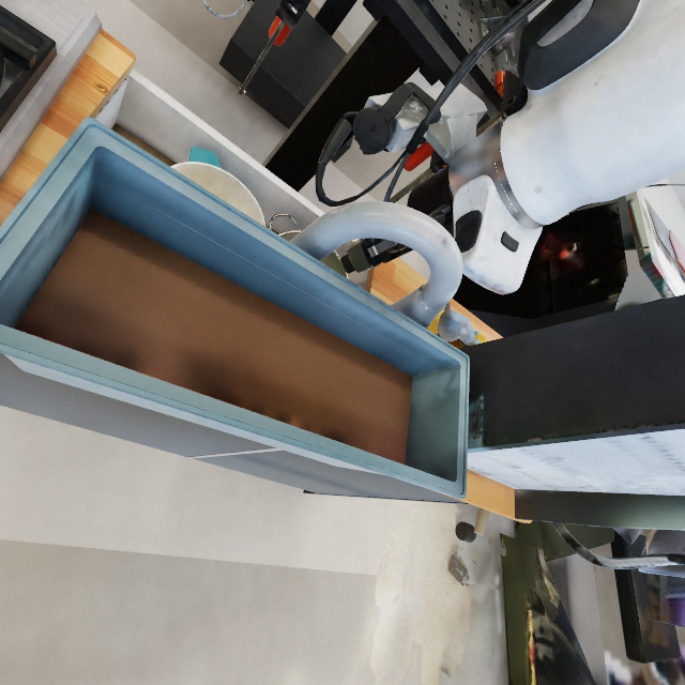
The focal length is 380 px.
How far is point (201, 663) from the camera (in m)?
0.763
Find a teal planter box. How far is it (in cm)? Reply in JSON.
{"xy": [227, 306], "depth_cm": 21.8}
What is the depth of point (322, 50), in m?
1.300
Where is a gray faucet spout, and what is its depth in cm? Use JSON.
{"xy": [447, 262], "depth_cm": 21.4}
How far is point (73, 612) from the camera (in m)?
0.663
